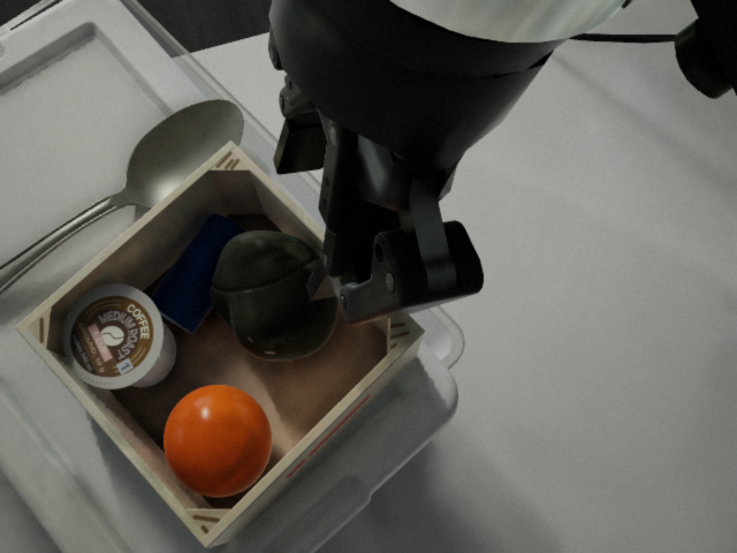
From the lens, the toy orange at x=238, y=430 is about 0.347 meters away.
Between point x=112, y=189 and the dark toy fruit at x=252, y=301, the one more in the foreground is the dark toy fruit at x=252, y=301.
Looking at the silver spoon at x=176, y=148 and point x=559, y=336, the one further back is point x=559, y=336.
As the crow flies, point x=481, y=97 to the silver spoon at x=176, y=148 is 0.286 meters.
